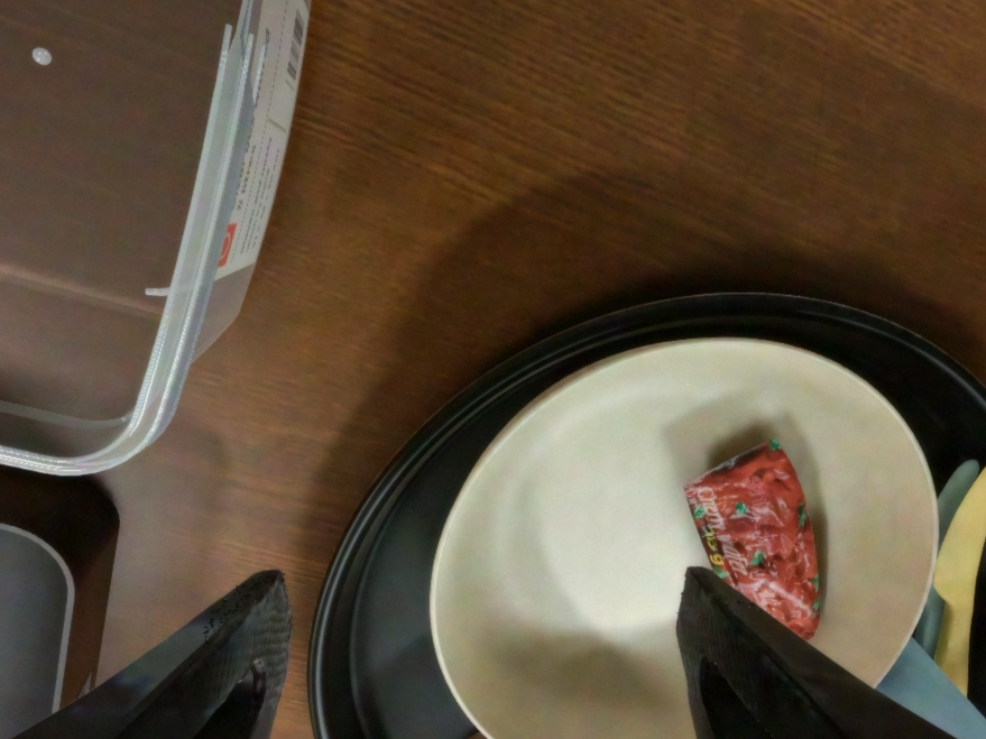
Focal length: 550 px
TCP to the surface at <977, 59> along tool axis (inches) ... 7
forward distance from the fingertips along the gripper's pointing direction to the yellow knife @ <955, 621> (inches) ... 5
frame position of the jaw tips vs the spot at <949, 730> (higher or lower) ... higher
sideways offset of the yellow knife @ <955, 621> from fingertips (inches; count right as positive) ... 9
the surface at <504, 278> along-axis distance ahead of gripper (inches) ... 6
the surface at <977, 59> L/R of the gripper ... right
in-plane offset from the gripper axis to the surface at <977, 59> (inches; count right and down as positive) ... (8, -4)
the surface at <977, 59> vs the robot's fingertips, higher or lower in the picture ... higher
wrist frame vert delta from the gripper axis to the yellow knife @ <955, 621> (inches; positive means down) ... 6
